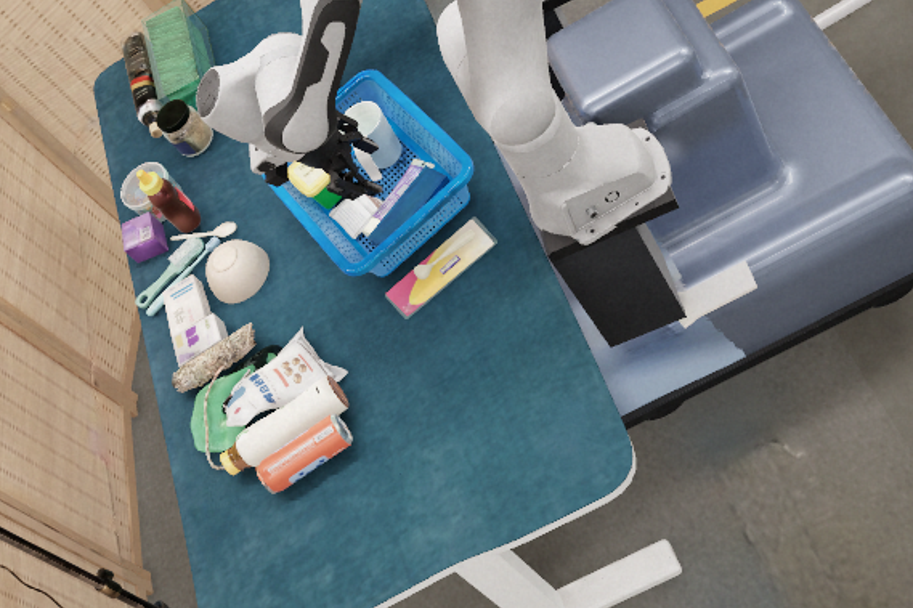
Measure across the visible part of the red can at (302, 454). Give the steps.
Actual span ≈ 15.9 cm
Edge pixels: (261, 482), (346, 425)
Apparent span = √((346 - 261)² + (482 - 425)²) = 102 px
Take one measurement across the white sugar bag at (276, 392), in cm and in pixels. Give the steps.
Actual span ≈ 17.6 cm
Edge pixels: (239, 425), (318, 356)
Apparent span = √((318 - 239)² + (425 - 356)²) = 105 px
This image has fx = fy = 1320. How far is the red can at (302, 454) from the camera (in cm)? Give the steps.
Depth = focal length × actual span / apparent span = 1320 × 15.9 / 102 = 205.8 cm
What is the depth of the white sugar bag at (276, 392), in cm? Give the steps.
Depth = focal length × actual span / apparent span = 1320 × 17.6 / 105 = 221.3 cm
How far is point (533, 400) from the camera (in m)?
1.943
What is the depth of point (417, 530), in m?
1.931
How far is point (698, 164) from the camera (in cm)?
224.8
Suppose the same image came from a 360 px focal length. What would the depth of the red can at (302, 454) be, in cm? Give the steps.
Depth = focal length × actual span / apparent span = 360 × 15.9 / 102 = 56.1 cm
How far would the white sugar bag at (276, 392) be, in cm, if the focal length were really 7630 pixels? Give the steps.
Depth = focal length × actual span / apparent span = 7630 × 17.6 / 105 = 1278.9 cm
